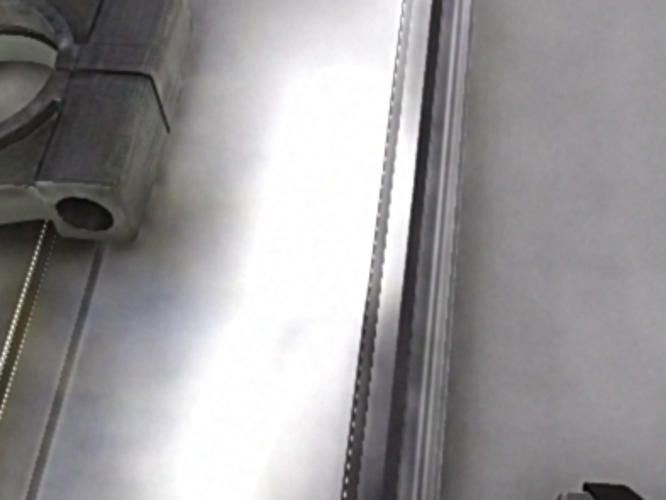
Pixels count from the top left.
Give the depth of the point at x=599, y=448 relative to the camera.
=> 14.5 cm
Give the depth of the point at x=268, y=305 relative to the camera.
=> 15.7 cm
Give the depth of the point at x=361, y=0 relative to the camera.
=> 18.7 cm
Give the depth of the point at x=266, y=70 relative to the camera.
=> 18.1 cm
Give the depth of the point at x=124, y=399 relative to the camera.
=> 15.1 cm
